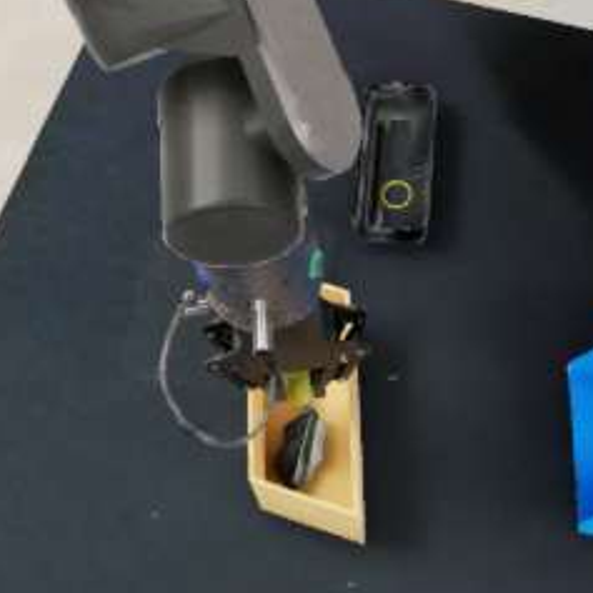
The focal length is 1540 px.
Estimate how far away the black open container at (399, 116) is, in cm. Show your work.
True size ≈ 4.9 cm
Edges: (358, 160), (432, 166)
Apparent size = √((432 - 358)² + (166 - 160)²) = 74 px
Distance from the camera = focal length · true size / apparent size = 1540 · 4.9 / 74 = 102.0 cm
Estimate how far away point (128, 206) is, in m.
1.023
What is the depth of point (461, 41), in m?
1.051
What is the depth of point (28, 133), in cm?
194.4
